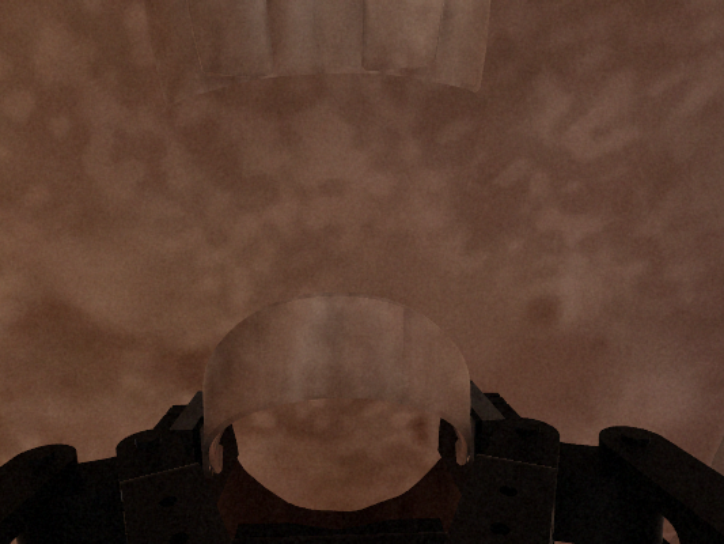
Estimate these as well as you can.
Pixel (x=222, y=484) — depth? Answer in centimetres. about 12.8 centimetres
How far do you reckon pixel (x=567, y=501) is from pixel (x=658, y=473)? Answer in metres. about 0.017 metres
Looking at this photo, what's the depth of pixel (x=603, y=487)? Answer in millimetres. about 101 millimetres
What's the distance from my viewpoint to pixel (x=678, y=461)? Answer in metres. about 0.097 metres
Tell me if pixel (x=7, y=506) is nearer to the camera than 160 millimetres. yes
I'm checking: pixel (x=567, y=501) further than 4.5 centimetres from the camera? yes
